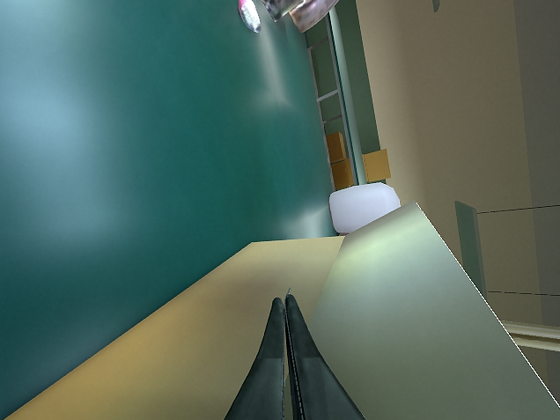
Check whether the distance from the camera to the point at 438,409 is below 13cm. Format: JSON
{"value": true}
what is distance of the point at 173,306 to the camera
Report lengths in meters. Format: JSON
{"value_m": 0.240}
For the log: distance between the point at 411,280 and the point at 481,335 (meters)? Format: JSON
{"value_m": 0.052}
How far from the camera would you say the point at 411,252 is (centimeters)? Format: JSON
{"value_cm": 15.2}
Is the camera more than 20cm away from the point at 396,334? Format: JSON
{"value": false}
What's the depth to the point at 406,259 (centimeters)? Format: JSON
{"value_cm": 14.8}
